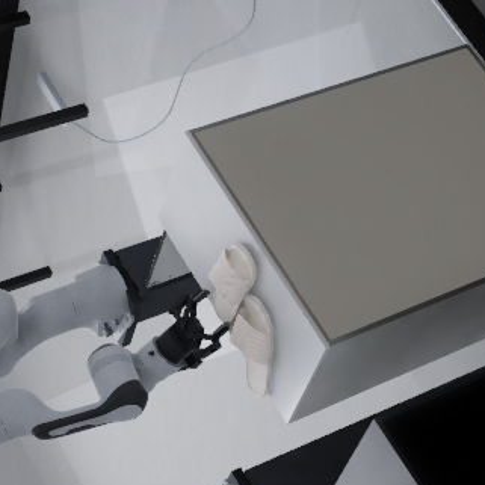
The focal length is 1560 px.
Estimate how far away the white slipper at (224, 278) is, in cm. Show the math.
Real span: about 9.3 cm
Edges: (211, 271), (247, 292)
Span in pixels = sqrt((247 - 211)^2 + (292 - 271)^2) = 42 px
Depth = focal length * real span / span in pixels = 1560 * 9.3 / 42 = 345.4 cm
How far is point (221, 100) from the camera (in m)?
5.048
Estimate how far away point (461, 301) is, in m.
3.359
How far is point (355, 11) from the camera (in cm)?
425.3
